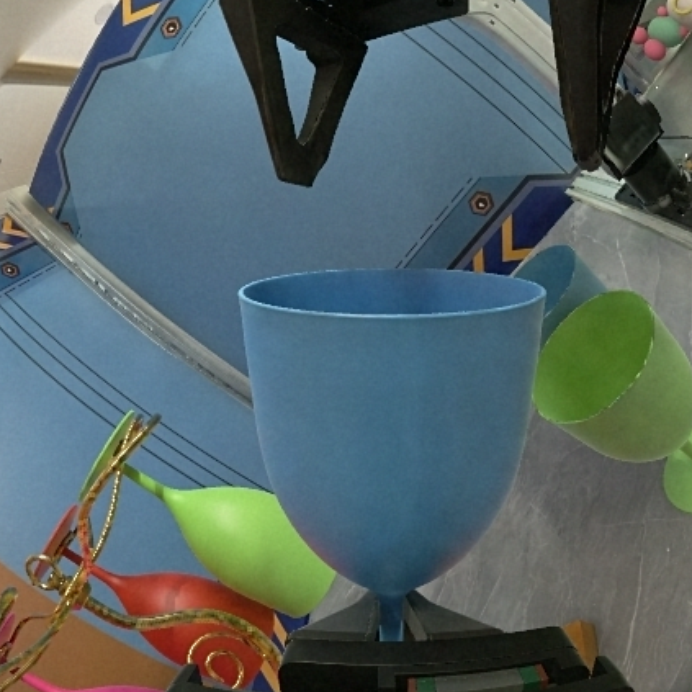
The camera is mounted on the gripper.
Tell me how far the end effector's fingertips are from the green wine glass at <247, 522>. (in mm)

128 mm in a straight line.

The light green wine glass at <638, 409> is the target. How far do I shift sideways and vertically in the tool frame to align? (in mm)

It's 117 mm to the right and 74 mm up.

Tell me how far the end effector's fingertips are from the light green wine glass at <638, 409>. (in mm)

140 mm in a straight line.

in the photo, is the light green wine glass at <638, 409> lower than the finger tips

No.

